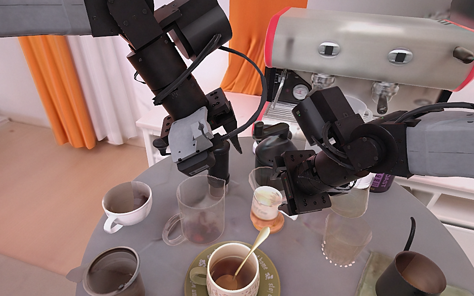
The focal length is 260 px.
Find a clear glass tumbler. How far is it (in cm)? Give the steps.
Position in the image: (342, 236)
Edges: (326, 258), (358, 215)
Apparent size = √((358 − 326)² + (258 − 215)²) = 54 px
Physical size ≈ 10.9 cm
Depth = focal length × physical size ÷ apparent size = 260 × 10.9 ÷ 54 = 52.5 cm
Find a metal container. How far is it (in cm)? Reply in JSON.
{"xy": [121, 272], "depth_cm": 46.8}
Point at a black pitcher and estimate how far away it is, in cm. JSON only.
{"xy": [404, 280], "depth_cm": 39.9}
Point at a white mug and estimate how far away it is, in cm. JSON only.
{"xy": [123, 196], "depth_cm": 61.5}
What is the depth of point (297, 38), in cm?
81.0
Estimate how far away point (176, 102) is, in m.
0.333
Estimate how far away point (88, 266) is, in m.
0.409
